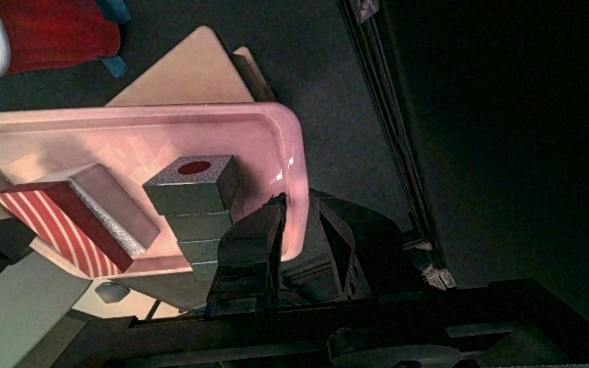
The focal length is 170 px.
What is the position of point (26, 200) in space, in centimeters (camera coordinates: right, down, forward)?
(-14.0, 0.8, 9.1)

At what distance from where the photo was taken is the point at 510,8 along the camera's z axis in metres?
0.08

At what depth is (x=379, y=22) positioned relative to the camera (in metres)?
0.18

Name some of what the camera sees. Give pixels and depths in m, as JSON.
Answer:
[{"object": "white block", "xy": [132, 224], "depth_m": 0.131}, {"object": "green block", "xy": [209, 176], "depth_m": 0.096}, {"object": "red block", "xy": [59, 205], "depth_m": 0.095}]

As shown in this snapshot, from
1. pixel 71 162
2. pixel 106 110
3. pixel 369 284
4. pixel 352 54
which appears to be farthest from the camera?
pixel 352 54

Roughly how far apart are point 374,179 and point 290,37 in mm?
236

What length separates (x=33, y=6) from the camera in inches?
4.65

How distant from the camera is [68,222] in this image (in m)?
0.10

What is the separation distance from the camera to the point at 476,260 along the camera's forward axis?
23.9 centimetres

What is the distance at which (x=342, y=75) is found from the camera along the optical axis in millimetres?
214

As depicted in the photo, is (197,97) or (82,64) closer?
(197,97)

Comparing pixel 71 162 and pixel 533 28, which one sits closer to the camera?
pixel 533 28

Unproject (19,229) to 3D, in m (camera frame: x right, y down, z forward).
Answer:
(-0.186, 0.031, 0.117)

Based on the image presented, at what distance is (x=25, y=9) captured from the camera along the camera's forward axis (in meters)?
0.11

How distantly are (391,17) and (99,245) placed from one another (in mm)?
286

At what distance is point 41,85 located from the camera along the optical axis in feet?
0.71

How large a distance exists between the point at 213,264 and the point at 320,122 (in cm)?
21.1

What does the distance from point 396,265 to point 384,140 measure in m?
0.24
